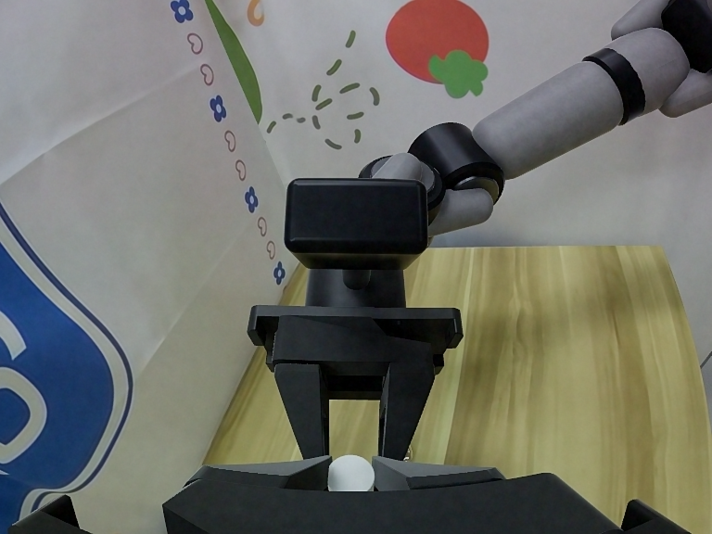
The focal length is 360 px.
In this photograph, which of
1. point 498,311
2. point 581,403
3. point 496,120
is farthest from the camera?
point 498,311

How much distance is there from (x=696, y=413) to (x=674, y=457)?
59 mm

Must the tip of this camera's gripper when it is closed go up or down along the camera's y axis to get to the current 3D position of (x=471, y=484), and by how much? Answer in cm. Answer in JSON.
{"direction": "up", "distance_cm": 4.1}

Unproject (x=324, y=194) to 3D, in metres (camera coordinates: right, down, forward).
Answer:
(-0.009, -0.021, 0.102)

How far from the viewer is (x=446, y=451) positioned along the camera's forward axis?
1.097ft

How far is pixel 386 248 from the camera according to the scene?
10.1cm

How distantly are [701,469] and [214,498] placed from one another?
436 mm

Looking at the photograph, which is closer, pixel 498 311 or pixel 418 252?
pixel 418 252

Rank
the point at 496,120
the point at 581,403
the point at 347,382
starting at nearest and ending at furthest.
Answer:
the point at 347,382 → the point at 496,120 → the point at 581,403

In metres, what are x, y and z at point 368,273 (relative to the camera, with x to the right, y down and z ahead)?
(0.006, 0.003, 0.164)

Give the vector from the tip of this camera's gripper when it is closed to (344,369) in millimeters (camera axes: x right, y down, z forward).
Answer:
(-4, -32, 35)

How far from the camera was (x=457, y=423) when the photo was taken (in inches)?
13.89

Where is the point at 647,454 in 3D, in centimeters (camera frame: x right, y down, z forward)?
(29.3, 18.9, 24.6)

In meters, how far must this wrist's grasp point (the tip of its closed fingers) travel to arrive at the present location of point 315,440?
0.02

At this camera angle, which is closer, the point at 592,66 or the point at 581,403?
the point at 592,66

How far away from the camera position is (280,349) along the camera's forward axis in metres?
0.15

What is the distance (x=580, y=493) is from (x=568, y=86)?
356mm

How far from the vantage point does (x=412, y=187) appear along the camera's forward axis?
10.2 cm

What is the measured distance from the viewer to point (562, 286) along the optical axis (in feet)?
1.41

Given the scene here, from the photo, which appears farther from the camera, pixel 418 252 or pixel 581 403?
pixel 581 403

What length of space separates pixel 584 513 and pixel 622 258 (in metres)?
0.52

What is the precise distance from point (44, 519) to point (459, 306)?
1.544ft

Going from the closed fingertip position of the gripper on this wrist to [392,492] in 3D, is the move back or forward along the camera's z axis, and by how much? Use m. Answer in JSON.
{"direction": "back", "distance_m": 0.071}

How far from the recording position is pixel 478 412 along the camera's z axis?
1.160 ft

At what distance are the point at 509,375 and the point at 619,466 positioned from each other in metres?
0.17

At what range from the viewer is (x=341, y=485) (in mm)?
102

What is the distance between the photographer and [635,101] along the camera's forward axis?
0.652ft
